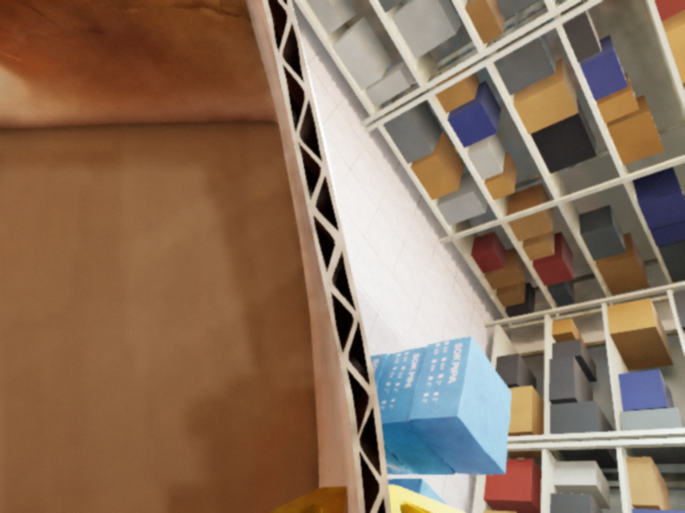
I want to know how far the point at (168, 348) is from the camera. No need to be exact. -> About 37 centimetres
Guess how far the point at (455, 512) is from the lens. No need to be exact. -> About 7 centimetres
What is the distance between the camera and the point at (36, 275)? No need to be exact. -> About 37 centimetres
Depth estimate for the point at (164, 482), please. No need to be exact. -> About 35 centimetres
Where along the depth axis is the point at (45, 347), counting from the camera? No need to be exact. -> About 36 centimetres
